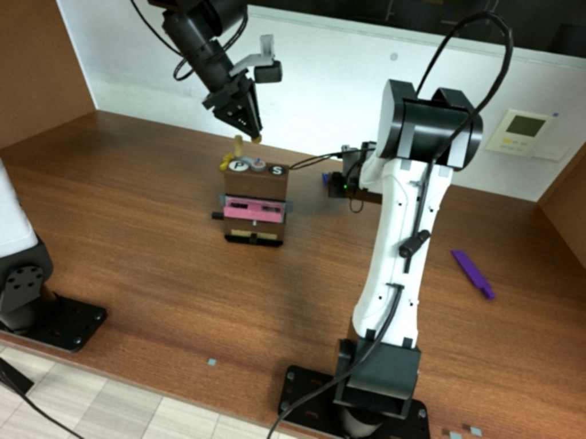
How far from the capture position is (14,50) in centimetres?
79.1

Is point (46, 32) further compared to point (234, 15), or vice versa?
point (46, 32)

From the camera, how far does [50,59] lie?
0.89 metres

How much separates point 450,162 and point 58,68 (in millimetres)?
1212

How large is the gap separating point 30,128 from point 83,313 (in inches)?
31.21

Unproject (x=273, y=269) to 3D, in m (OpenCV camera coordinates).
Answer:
(-0.042, 0.106, 0.587)

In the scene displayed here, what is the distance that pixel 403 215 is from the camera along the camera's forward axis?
0.958ft

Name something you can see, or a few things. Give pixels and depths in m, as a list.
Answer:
- drawer [251,234]: 0.628 m
- pink open-top container [250,213]: 0.554 m
- crank [238,139]: 0.545 m
- purple slab [458,255]: 0.676 m

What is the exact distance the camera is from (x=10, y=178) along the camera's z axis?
714 millimetres

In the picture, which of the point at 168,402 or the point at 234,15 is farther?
the point at 168,402

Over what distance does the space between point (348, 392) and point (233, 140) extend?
897 millimetres

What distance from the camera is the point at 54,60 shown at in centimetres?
89.8

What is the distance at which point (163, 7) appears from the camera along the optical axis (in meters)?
0.37

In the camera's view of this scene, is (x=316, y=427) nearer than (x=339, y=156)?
Yes

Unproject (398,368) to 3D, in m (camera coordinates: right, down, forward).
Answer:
(0.111, 0.157, 0.291)

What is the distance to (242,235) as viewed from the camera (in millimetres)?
641

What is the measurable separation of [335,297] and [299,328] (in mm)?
102

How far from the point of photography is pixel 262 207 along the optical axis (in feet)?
2.05
